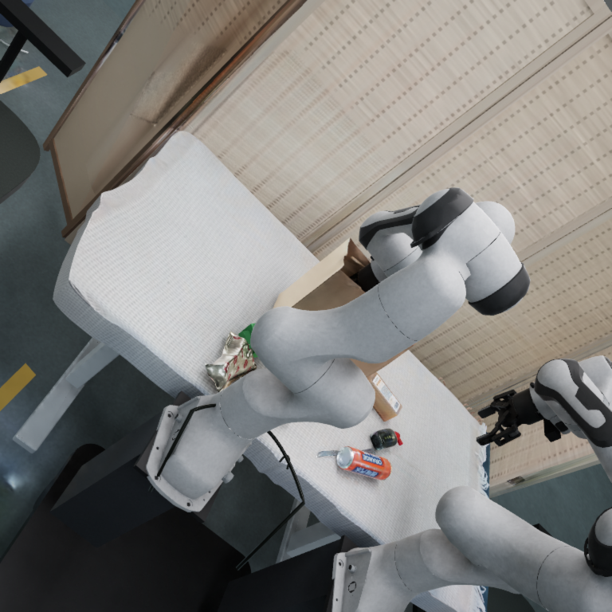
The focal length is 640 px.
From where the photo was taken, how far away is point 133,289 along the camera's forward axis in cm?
136.2

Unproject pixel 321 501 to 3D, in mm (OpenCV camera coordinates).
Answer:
(36, 454, 1484)

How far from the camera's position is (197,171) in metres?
1.738

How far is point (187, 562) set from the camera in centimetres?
179.2

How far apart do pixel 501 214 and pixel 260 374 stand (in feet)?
1.644

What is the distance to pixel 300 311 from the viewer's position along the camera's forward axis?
1063 millimetres

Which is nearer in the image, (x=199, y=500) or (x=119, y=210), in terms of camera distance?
(x=199, y=500)

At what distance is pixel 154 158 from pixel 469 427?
130.7 cm

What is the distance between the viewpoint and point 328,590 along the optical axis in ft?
4.383

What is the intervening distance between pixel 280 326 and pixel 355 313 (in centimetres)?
12.5

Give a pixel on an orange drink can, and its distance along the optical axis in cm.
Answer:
(376,464), 157.0 cm

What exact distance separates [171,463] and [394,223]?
62.3cm

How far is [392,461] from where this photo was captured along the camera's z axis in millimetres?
1719

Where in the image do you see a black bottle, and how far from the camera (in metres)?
(384, 435), 1.691 metres

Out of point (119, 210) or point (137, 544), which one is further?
point (137, 544)

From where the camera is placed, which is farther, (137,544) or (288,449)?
(137,544)

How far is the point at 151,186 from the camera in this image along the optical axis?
157.1 cm

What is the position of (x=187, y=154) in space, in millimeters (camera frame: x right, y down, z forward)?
(-323, -412, 1745)

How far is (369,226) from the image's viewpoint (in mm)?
1362
